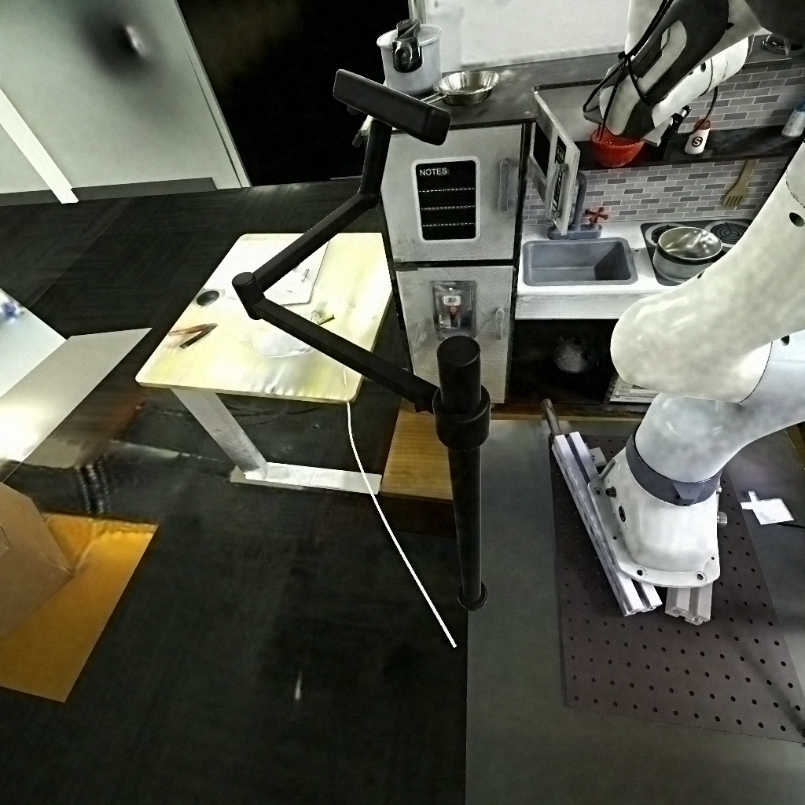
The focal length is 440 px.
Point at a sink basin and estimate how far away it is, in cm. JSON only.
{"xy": [607, 251], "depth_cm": 113.5}
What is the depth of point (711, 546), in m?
0.61
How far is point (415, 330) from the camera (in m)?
1.22
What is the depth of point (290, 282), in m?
1.48
